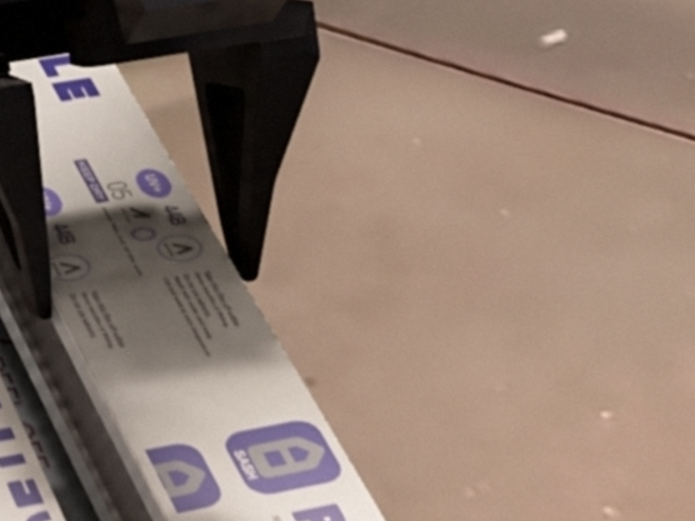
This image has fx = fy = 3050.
Depth to pixel column 88, row 361, please. Tell me briefly. Estimated at 866 mm.
Let me know the depth of pixel column 18, row 194. Tell me briefly. The camera is 867 mm from pixel column 18, row 194.
Estimate the distance between the camera and pixel column 34, row 275. Tell me briefly. It's about 882 mm away.
